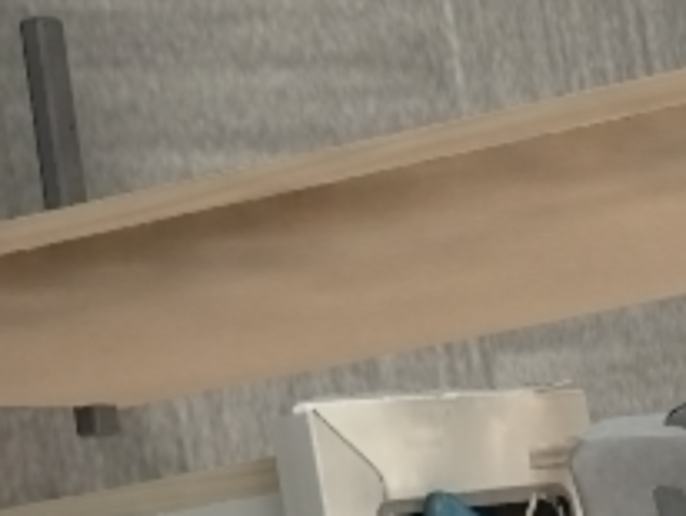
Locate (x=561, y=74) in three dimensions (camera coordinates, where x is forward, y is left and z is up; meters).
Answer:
(4.725, -0.166, 0.140)

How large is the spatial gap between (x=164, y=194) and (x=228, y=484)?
8.90 inches

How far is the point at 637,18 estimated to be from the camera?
15.927 ft

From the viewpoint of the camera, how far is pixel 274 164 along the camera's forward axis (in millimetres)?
3121

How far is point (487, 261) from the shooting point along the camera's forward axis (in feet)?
11.622

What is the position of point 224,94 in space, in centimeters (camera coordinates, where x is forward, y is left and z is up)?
(428.4, 8.2, 11.3)

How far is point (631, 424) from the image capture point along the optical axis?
2.925 m

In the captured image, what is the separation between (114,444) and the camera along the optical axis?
407.7 centimetres

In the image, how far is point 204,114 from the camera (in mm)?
4255

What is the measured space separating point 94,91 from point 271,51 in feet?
0.804

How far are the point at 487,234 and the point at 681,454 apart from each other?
0.530 m

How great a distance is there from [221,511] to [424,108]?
1.568m

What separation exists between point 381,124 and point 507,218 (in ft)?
3.673

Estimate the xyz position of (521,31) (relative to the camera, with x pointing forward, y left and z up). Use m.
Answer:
(4.681, -0.135, 0.171)

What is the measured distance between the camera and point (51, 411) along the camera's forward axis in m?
4.018

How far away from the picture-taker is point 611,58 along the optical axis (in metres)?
4.802

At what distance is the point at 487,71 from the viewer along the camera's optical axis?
15.169ft
